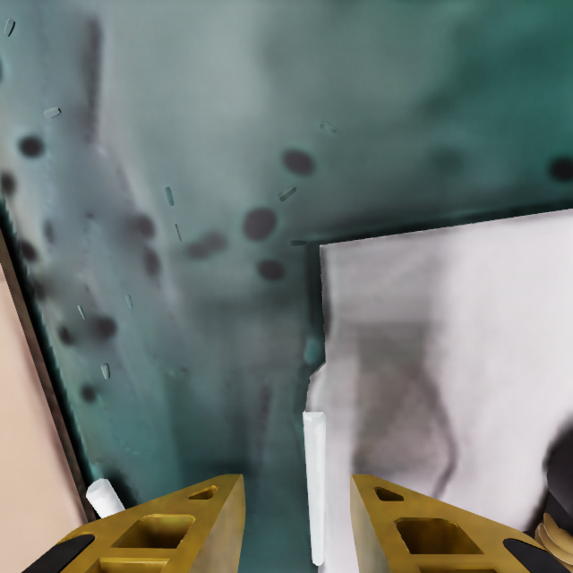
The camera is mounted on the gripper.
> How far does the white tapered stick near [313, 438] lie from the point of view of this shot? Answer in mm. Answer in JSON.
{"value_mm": 83}
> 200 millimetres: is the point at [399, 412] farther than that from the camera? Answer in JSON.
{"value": false}
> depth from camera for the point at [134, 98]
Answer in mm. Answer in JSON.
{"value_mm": 69}
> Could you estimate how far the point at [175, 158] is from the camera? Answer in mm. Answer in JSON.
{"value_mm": 72}
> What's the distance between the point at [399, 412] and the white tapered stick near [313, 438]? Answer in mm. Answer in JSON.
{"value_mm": 22}
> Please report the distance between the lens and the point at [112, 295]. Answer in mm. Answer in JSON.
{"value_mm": 81}
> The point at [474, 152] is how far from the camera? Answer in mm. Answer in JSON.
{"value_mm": 70}
